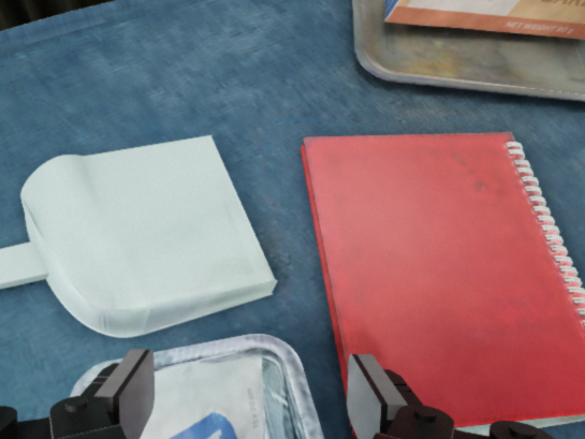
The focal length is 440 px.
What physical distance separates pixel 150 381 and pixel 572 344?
0.280 metres

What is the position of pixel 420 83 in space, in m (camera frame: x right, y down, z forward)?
(0.101, -0.110, 0.388)

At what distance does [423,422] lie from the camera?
102mm

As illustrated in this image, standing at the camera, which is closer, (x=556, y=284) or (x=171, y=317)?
(x=171, y=317)

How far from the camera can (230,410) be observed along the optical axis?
0.705 feet

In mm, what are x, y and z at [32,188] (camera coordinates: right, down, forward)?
(-173, -20, 277)

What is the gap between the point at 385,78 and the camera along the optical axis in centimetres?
38.3

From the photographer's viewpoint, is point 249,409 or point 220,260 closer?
point 249,409

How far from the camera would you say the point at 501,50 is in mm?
448

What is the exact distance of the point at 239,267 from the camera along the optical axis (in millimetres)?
282

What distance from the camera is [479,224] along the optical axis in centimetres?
33.7

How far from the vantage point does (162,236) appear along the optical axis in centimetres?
27.4

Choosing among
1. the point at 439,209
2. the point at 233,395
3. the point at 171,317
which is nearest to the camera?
the point at 233,395

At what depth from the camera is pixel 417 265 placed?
0.310 metres

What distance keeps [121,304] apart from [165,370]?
60 mm

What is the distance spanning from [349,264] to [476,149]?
151mm

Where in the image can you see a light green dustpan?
[155,273]
